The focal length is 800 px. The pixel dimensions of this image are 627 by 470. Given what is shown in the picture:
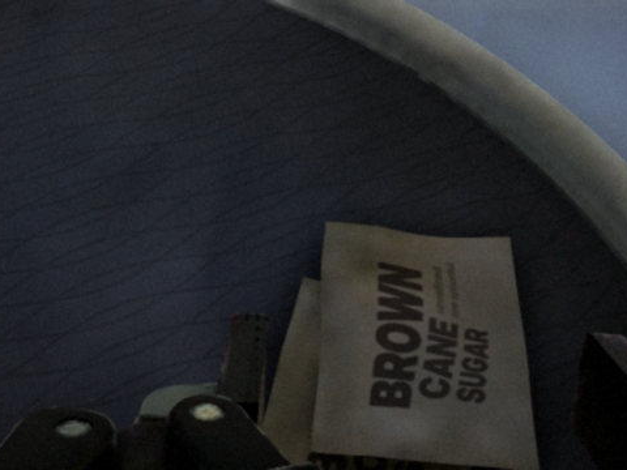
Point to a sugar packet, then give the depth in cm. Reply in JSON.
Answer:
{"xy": [466, 392], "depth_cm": 18.4}

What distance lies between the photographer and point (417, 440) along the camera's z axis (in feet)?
0.583

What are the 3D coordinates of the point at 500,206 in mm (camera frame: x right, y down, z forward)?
(52, -8, 224)

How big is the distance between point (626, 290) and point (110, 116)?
15.1 centimetres

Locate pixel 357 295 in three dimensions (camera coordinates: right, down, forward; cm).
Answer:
(1.1, 1.5, 19.7)

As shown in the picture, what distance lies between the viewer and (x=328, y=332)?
0.631 feet

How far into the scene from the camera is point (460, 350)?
189 mm

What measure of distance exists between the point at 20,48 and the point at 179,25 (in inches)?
1.99

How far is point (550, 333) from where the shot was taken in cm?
20.4

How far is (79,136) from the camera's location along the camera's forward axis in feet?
0.753

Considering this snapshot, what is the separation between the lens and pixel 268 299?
0.672 ft

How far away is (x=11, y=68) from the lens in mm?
242

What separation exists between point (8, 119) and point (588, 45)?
198 millimetres

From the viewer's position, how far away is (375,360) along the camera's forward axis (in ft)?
0.610

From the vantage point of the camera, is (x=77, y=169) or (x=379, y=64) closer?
(x=77, y=169)

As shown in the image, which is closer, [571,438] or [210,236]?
[571,438]

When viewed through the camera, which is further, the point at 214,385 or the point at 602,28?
the point at 602,28

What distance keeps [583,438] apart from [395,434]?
39mm
